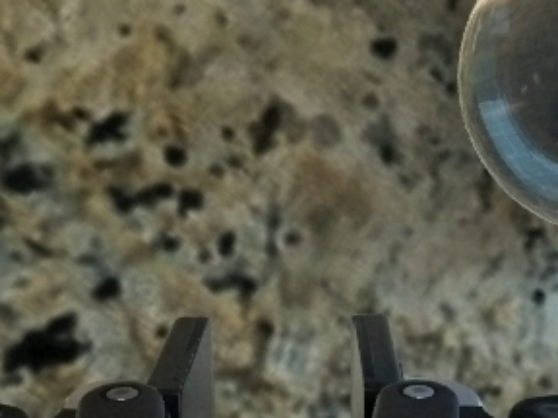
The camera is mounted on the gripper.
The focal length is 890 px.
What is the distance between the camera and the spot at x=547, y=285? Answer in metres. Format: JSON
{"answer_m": 0.25}
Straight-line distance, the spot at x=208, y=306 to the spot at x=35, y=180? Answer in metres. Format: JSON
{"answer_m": 0.05}
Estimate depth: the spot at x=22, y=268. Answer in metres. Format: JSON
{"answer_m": 0.22}
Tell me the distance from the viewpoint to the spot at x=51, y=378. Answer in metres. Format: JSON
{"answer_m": 0.22}
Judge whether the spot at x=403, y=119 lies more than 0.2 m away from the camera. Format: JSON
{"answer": true}
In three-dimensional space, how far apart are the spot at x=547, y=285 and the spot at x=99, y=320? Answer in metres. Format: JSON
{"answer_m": 0.12}
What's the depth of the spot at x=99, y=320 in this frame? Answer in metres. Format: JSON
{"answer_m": 0.22}
